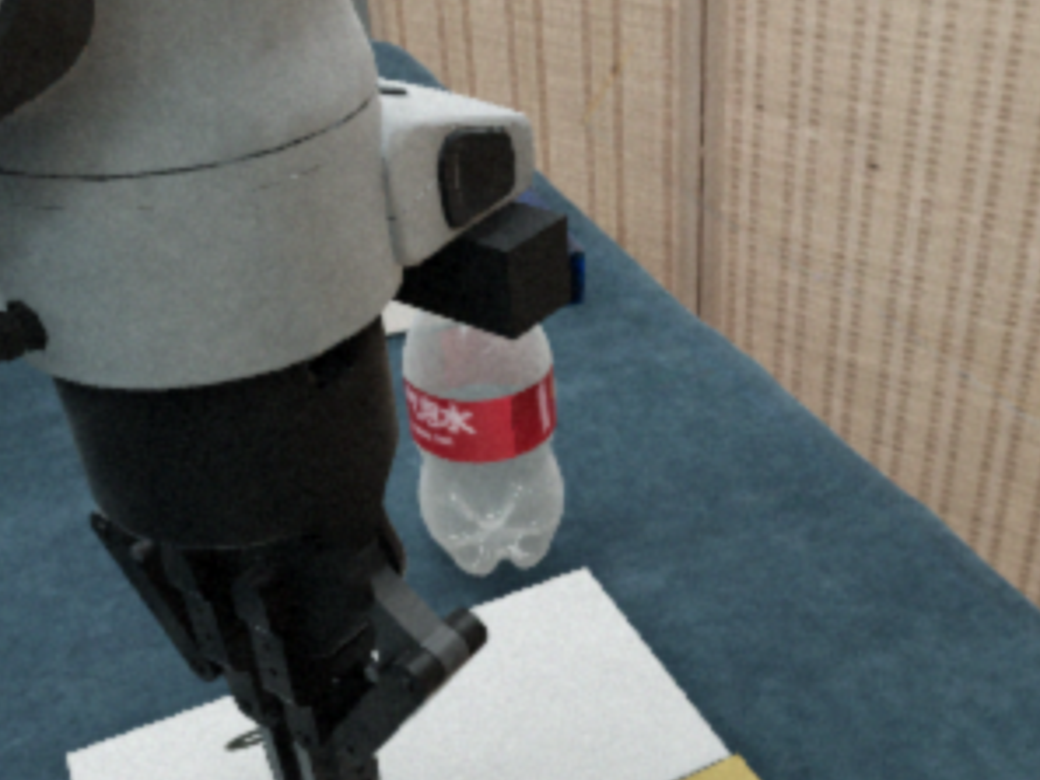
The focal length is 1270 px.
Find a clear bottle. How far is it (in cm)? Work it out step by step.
Pixel: (495, 508)
Edge pixels: (413, 444), (553, 432)
Span in pixels = √((553 - 413)² + (444 - 432)²) = 141 px
Real span ≈ 5.5 cm
Depth = focal length × real span / span in pixels = 1270 × 5.5 / 141 = 49.5 cm
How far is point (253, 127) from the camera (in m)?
0.236
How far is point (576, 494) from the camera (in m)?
0.586
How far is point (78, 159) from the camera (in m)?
0.229
